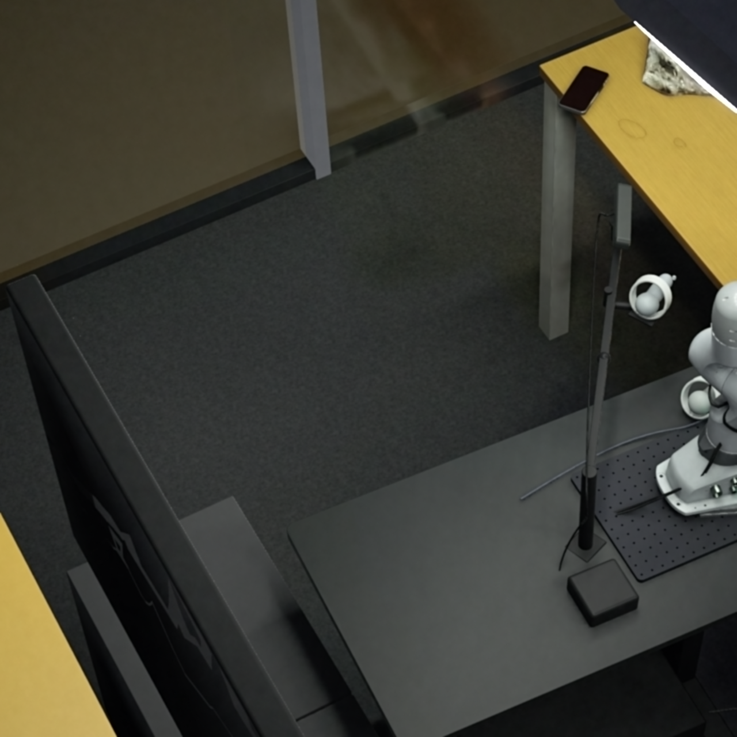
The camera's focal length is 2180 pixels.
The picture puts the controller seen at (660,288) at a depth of 4.7 m.
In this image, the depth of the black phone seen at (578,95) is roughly 5.3 m.
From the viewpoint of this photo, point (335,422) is 6.0 m away.
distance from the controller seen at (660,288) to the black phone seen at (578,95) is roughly 0.8 m
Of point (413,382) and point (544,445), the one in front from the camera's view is point (544,445).
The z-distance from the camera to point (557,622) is 4.5 m.
